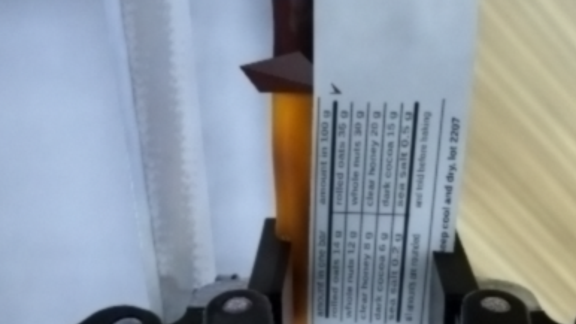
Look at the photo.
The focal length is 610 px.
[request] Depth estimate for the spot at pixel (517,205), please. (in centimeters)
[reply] 28.6
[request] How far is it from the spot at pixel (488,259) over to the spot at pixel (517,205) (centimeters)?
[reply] 3.1
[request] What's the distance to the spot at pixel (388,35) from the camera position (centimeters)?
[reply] 11.7
